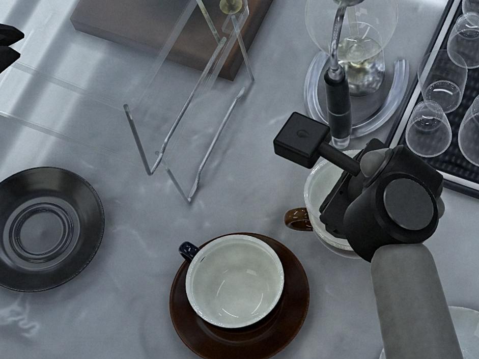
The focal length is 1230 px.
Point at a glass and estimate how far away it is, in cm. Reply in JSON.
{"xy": [420, 132], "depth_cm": 136.9}
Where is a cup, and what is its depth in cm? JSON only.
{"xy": [250, 294], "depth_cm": 135.3}
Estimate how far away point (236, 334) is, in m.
1.345
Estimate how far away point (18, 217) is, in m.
1.421
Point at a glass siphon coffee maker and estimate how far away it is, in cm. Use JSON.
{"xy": [368, 25], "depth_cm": 130.2}
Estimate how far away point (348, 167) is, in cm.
115.2
